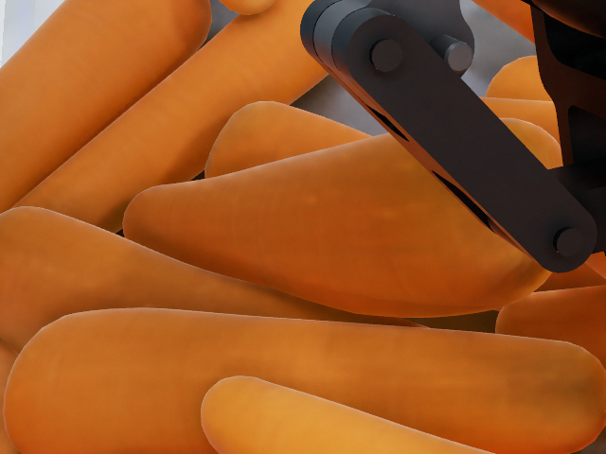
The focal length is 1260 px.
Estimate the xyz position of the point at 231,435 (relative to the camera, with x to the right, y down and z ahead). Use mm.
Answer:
(-15, 45, 273)

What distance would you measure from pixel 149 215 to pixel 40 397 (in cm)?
8.2

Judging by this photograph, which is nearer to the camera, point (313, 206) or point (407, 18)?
point (407, 18)

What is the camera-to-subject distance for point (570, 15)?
20.7 centimetres

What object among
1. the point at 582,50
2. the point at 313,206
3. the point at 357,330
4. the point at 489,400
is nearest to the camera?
the point at 582,50

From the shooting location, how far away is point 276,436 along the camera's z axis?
0.26 meters

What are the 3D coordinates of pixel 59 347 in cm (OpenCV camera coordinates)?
(-6.0, 3.0, 31.2)

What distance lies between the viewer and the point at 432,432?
27.8cm

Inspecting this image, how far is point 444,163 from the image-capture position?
0.664ft

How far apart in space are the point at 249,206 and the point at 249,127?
0.05 m

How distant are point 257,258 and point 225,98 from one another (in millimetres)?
87

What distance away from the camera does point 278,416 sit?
0.27 metres

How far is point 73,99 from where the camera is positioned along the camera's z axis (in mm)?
403

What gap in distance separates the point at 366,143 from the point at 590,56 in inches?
3.88

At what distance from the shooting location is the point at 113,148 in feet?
1.30

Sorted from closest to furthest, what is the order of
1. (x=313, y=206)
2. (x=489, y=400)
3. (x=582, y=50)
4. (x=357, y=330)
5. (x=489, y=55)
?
1. (x=582, y=50)
2. (x=489, y=400)
3. (x=357, y=330)
4. (x=313, y=206)
5. (x=489, y=55)

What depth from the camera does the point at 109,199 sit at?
390mm

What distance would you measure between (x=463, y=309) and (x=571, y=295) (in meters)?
0.04

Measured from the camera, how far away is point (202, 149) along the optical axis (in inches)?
15.97

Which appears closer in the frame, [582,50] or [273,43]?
[582,50]

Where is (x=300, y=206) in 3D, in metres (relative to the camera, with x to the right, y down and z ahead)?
(-0.001, -0.005, 0.320)

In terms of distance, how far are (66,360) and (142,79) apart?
0.452 feet

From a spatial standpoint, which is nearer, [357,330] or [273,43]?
[357,330]
